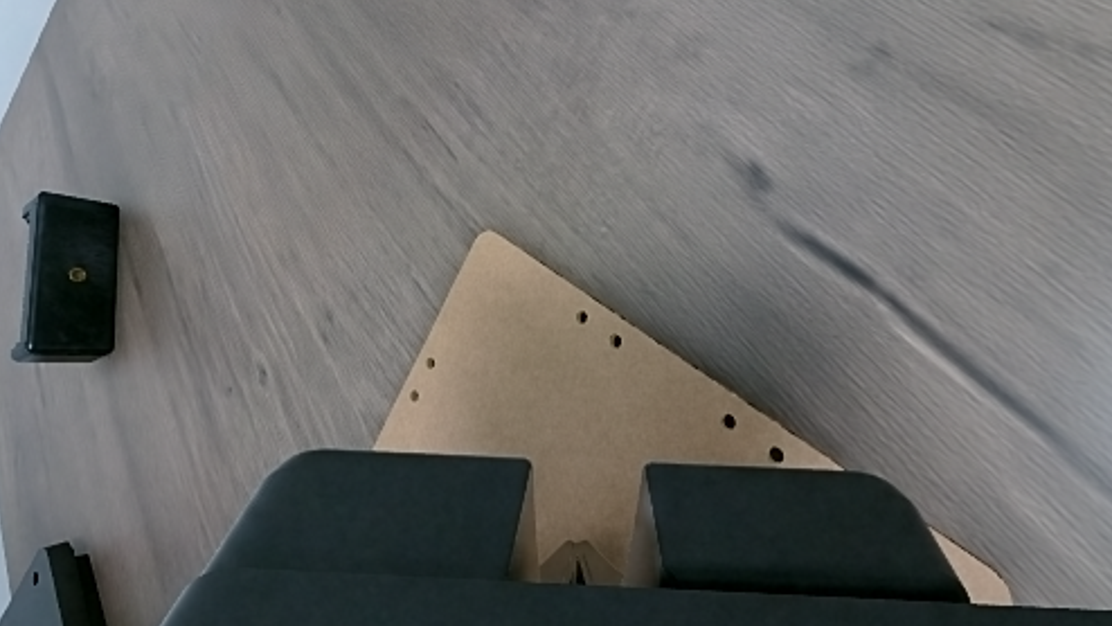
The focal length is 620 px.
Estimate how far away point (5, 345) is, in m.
0.403
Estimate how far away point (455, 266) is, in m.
0.195
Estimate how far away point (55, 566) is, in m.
0.283
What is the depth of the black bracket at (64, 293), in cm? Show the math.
True size ≈ 8.4 cm
Opposite edges: (61, 362), (70, 195)
Apparent size = sqrt((70 - 61)^2 + (362 - 195)^2) = 167 px
Depth = focal length * true size / apparent size = 620 * 8.4 / 167 = 31.2 cm
